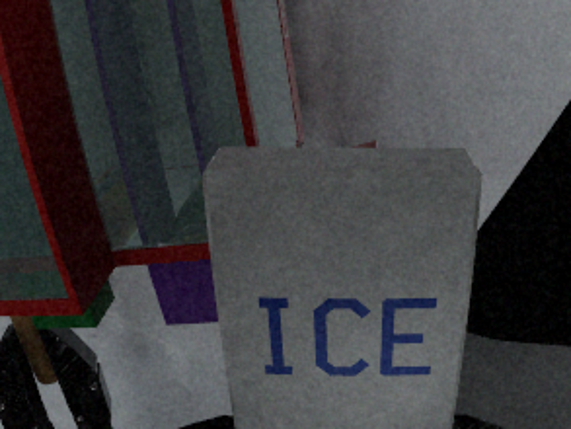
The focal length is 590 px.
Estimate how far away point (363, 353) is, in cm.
16.0
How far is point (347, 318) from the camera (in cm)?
15.6
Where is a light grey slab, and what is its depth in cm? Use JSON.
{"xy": [369, 233], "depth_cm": 14.7}
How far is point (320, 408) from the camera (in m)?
0.168
